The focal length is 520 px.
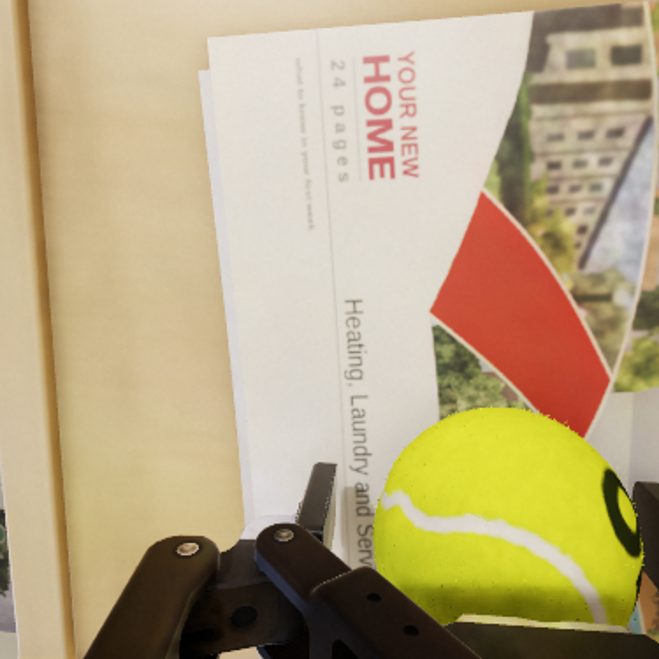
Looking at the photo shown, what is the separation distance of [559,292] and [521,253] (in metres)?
0.02

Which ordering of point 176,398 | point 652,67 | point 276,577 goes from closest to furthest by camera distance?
point 276,577 < point 652,67 < point 176,398

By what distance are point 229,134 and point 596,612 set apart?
0.514 feet

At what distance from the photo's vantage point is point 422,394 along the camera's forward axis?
16.3 cm

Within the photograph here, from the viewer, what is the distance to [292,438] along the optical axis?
0.566 ft

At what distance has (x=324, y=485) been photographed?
0.14 metres

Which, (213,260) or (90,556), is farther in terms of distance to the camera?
(90,556)

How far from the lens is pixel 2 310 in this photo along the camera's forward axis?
0.585ft

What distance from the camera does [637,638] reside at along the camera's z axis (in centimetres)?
8.1

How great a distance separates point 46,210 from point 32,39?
50 mm

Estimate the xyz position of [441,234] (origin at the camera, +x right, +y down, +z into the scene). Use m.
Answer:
(0.035, -0.028, 0.155)

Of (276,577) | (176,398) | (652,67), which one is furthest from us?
(176,398)

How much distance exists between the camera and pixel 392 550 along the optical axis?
118mm

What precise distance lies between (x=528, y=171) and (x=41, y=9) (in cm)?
15.4

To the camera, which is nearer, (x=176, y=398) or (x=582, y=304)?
(x=582, y=304)

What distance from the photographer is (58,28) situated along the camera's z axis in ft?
0.55

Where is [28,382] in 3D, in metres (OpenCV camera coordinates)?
(-0.098, 0.018, 0.181)

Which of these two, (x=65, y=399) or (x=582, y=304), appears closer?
(x=582, y=304)

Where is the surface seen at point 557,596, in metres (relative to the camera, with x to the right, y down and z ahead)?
(0.046, 0.054, 0.098)

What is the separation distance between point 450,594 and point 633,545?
4.2 centimetres

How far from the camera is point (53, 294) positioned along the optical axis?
0.18 meters

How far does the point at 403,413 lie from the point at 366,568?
78 mm

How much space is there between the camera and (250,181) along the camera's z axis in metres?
0.16
